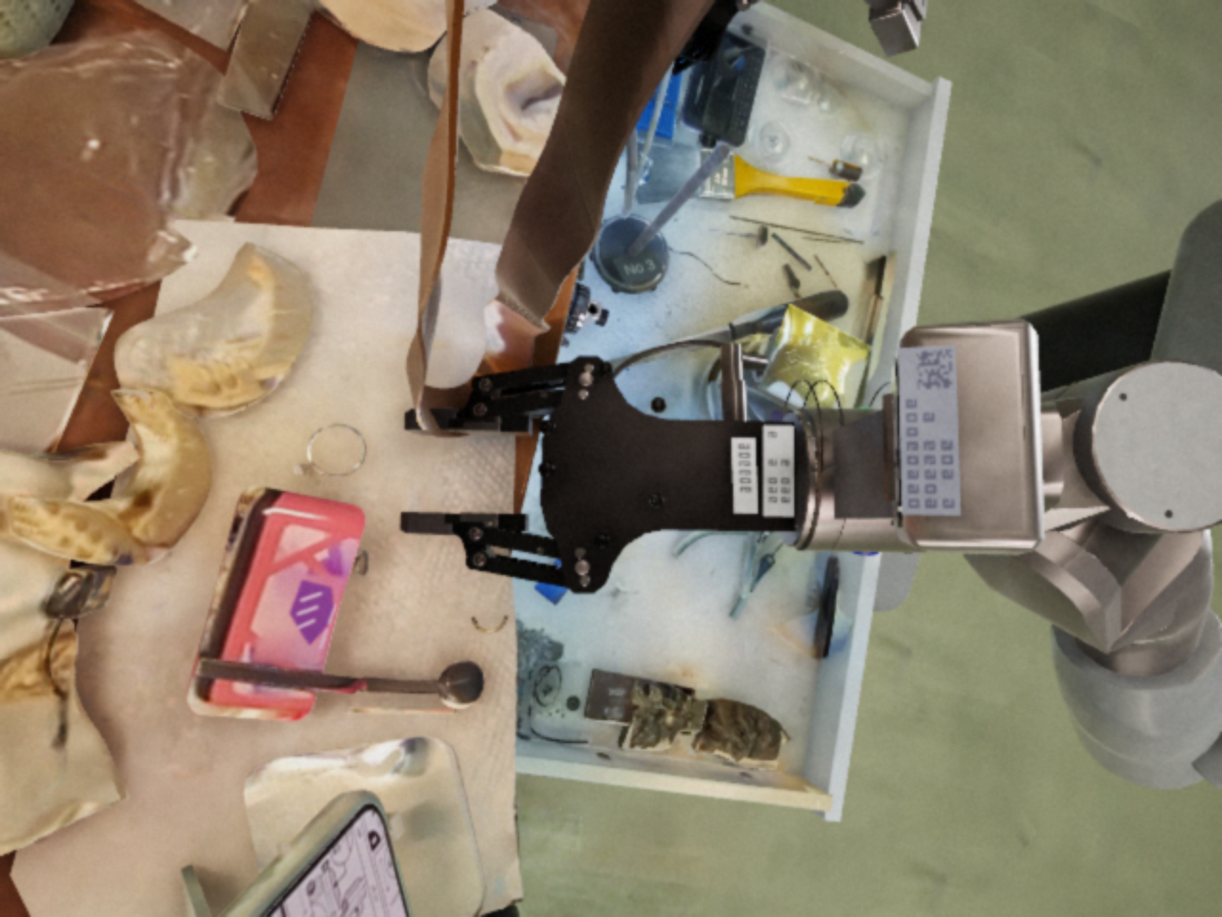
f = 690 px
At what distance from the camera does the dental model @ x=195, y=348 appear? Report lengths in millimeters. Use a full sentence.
The depth at the dental model @ x=195, y=348 is 265 millimeters.

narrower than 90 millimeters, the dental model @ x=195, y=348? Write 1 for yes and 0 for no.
1

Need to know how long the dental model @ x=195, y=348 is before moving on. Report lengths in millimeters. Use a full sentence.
From one end to the other, the dental model @ x=195, y=348 is roughly 69 millimeters.

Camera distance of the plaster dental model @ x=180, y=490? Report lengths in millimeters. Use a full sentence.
The distance from the camera to the plaster dental model @ x=180, y=490 comes out to 263 millimeters.

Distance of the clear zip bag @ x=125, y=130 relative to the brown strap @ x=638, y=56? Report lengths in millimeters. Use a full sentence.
A straight line from the brown strap @ x=638, y=56 to the clear zip bag @ x=125, y=130 would be 284 millimeters long.

